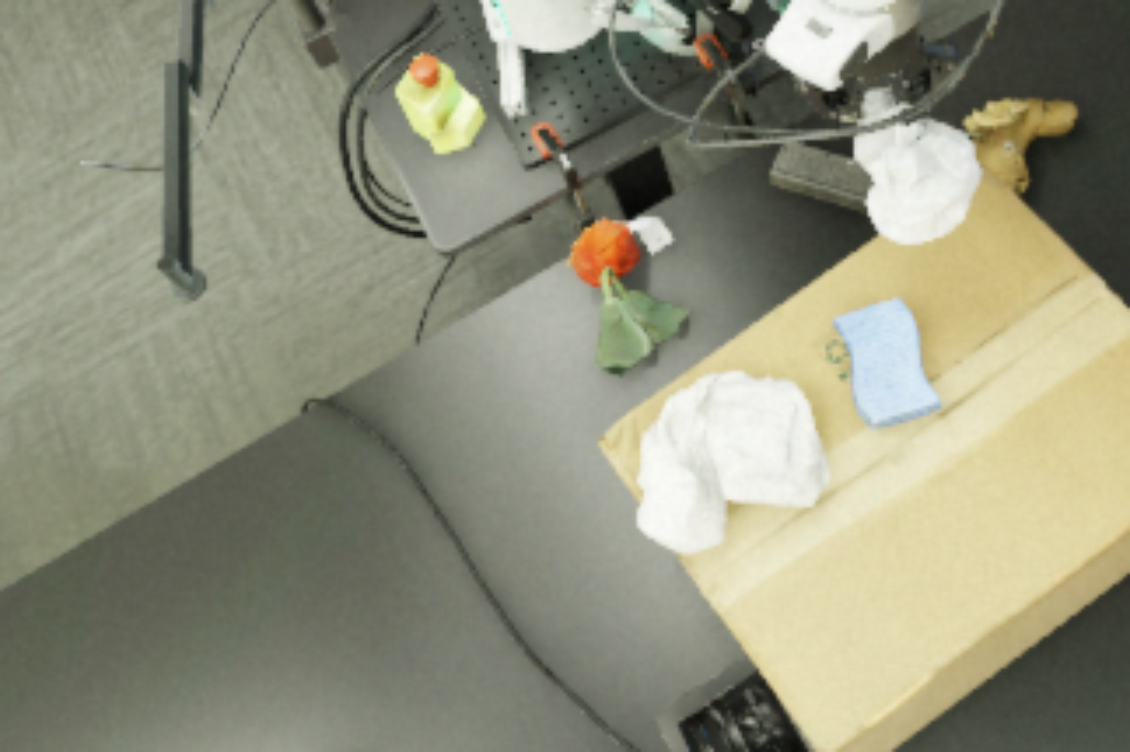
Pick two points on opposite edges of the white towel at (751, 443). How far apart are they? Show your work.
Physical size ≈ 16.5 cm
Endpoints: (644, 489), (811, 418)
Apparent size = √((811 − 644)² + (489 − 418)²) = 181 px
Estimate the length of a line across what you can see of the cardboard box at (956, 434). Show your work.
Physical size ≈ 46.2 cm
Endpoints: (717, 613), (1128, 307)
Apparent size = √((1128 − 717)² + (613 − 307)²) = 512 px
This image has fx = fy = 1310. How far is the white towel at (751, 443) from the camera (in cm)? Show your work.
Depth = focal length × physical size ÷ apparent size = 1310 × 16.5 ÷ 181 = 119.4 cm
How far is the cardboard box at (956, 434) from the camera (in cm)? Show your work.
Depth = focal length × physical size ÷ apparent size = 1310 × 46.2 ÷ 512 = 118.2 cm
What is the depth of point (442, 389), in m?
1.59
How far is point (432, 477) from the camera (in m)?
1.55
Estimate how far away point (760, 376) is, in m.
1.24
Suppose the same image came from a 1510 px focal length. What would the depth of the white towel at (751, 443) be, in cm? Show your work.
Depth = focal length × physical size ÷ apparent size = 1510 × 16.5 ÷ 181 = 137.7 cm
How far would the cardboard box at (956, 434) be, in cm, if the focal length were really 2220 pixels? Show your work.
Depth = focal length × physical size ÷ apparent size = 2220 × 46.2 ÷ 512 = 200.3 cm
